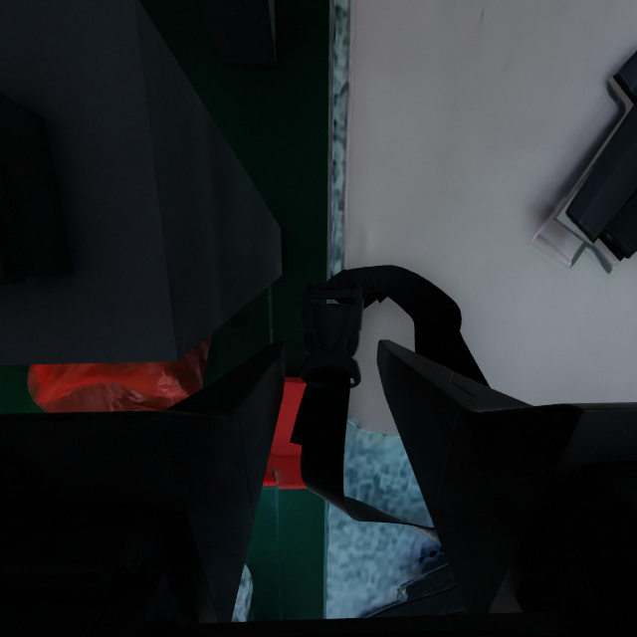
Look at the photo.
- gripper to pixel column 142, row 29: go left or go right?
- For pixel column 142, row 29, it's left.
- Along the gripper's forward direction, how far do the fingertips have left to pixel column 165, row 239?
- 26 mm.
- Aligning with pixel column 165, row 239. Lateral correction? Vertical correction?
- About 71 mm to the left and 42 mm up.
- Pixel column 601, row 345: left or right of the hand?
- My answer: right.
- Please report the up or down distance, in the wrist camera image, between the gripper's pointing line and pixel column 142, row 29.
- Pixel column 142, row 29 is 117 mm up.
